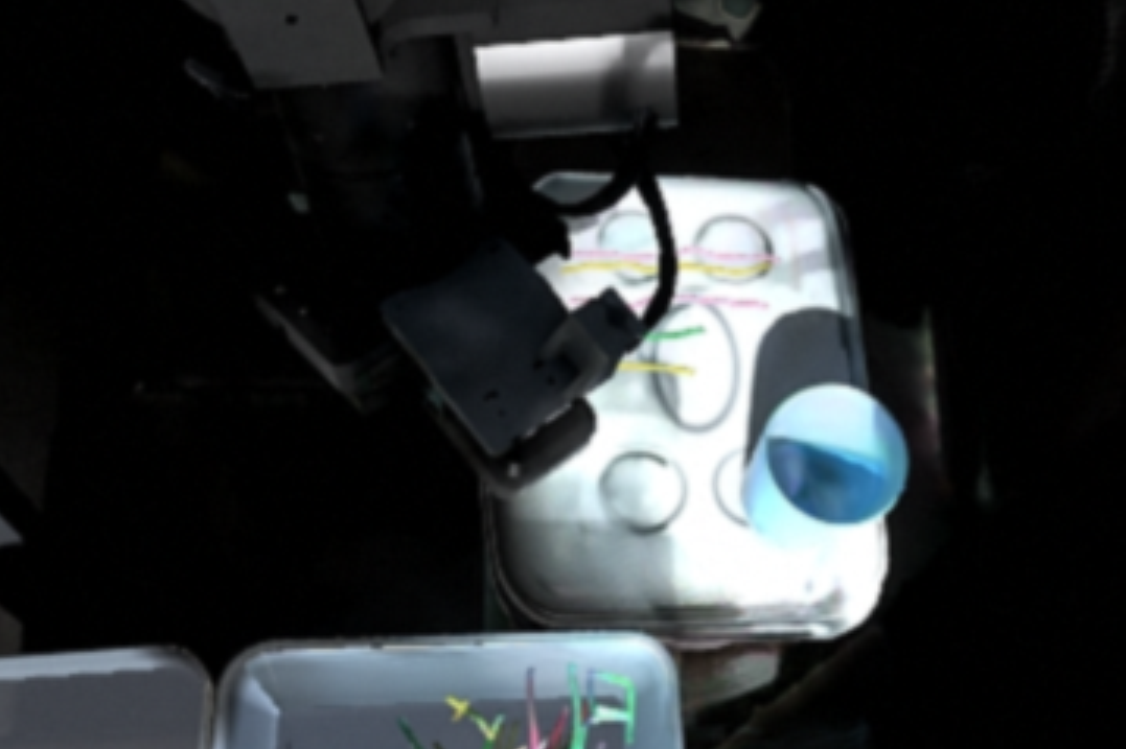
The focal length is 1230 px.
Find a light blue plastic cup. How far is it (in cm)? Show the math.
Pixel: (845, 437)
Edge pixels: (759, 439), (890, 504)
Size in the image = √((890 - 759)² + (504 - 439)²) = 146 px
Physical size ≈ 7.2 cm
Distance from the camera = focal length · physical size / size in the image = 1230 · 7.2 / 146 = 60.7 cm
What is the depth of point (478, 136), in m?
0.406
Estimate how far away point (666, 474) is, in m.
0.674
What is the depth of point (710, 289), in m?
0.716
